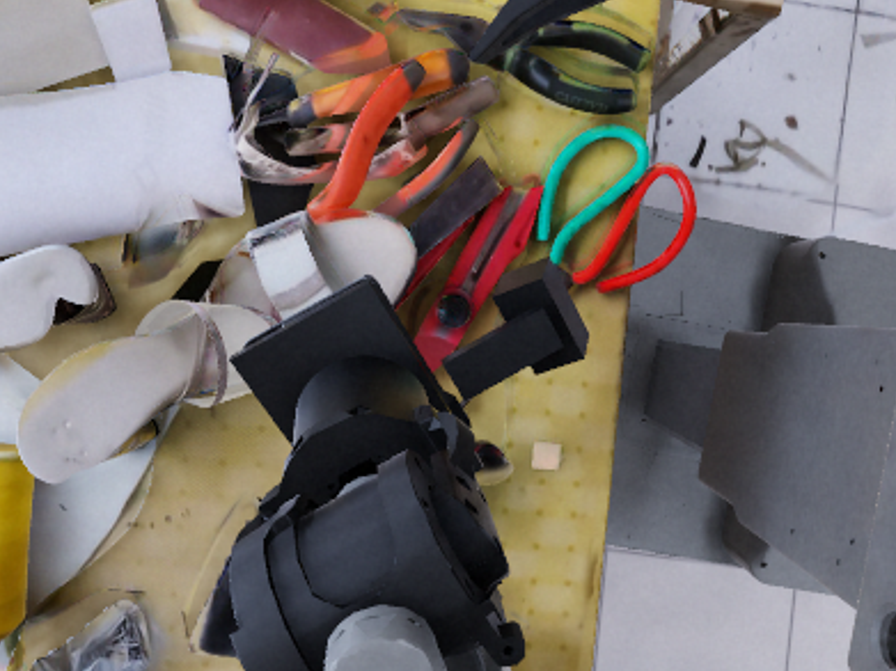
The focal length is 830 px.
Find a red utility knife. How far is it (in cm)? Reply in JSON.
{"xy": [466, 298], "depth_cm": 58.8}
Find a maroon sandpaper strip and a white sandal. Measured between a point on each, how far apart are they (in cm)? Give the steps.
Maroon sandpaper strip: pixel (241, 8), depth ≈ 57.5 cm
White sandal: pixel (108, 424), depth ≈ 51.7 cm
Difference across the image ≈ 28.8 cm
Depth difference = 57.5 - 51.7 = 5.8 cm
Total distance = sqrt(difference across the image^2 + depth difference^2) = sqrt(28.8^2 + 5.8^2) = 29.4 cm
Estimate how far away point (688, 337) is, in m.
1.23
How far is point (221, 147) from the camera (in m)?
0.55
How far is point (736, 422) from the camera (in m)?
0.79
